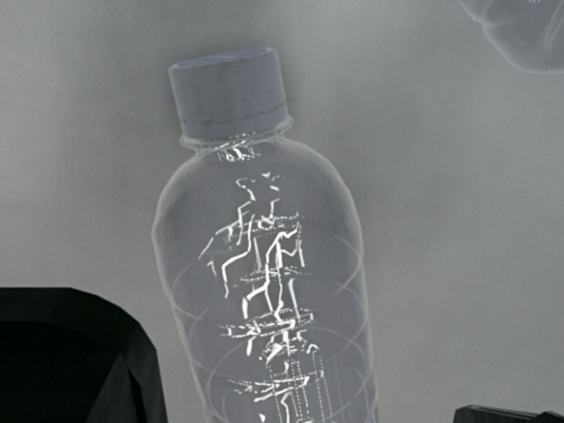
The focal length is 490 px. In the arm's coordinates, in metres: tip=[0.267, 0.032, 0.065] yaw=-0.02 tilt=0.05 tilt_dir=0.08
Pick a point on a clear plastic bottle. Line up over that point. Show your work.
Clear plastic bottle: at (249, 264)
Going straight down, the gripper lands at: (293, 374)
Error right in the image ~ -0.012 m
Error up in the image ~ 0.037 m
Image right, in the arm's axes = (cos(yaw), sin(yaw)) = (cos(-0.02), sin(-0.02)) = (1.000, -0.020)
Image up, in the arm's axes = (-sin(yaw), cos(yaw)) = (0.020, 1.000)
Move = error right * image right + error up * image up = -0.012 * (1.000, -0.020) + 0.037 * (0.020, 1.000) = (-0.011, 0.037) m
Target = tip + move = (0.267, 0.032) + (-0.011, 0.037) = (0.256, 0.069) m
Length of the move = sqrt((-0.011)**2 + 0.037**2) = 0.039 m
Lined up before the move (within 0.02 m)? 0.039 >= 0.02, so no
